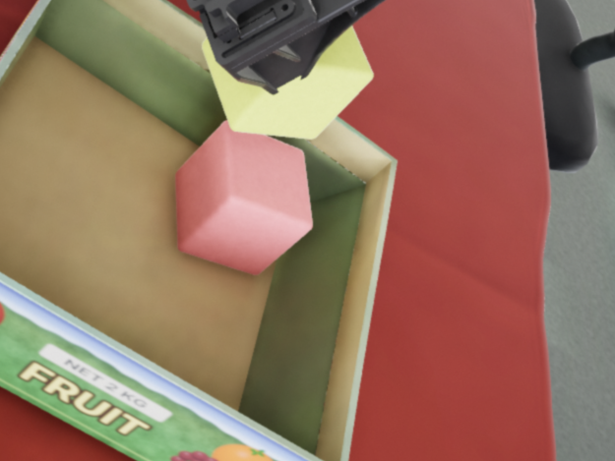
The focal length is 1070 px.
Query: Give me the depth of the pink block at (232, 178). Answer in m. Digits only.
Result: 0.615
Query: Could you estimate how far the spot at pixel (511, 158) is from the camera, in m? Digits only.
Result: 0.977
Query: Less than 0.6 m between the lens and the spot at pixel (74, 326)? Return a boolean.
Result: True
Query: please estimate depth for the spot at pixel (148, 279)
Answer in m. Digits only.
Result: 0.616
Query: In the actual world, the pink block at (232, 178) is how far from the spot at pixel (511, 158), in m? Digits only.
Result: 0.430
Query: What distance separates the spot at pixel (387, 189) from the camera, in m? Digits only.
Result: 0.689
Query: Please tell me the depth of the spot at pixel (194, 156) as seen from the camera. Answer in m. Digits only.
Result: 0.659
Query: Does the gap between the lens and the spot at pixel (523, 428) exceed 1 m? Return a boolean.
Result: False
